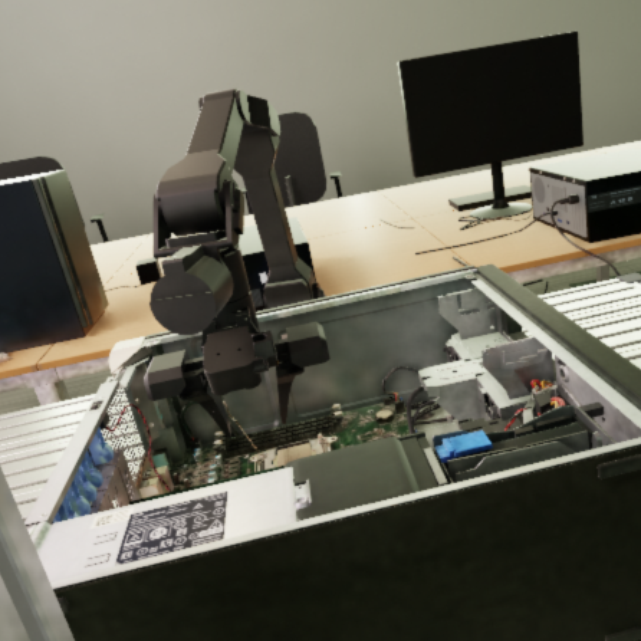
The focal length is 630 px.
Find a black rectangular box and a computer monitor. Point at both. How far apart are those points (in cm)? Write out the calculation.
Black rectangular box: at (470, 444), depth ≈ 42.7 cm
Computer monitor: at (522, 97), depth ≈ 184.9 cm
Difference in the image plane ≈ 79.9 cm
Depth difference = 184.9 - 42.7 = 142.2 cm
Straight-line distance = √(difference in the image plane² + depth difference²) = √(79.9² + 142.2²) = 163.1 cm
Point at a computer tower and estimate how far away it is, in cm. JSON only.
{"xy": [640, 203], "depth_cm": 149.7}
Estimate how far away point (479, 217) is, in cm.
194.0
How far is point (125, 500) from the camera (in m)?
0.555
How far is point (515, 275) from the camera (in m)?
1.475
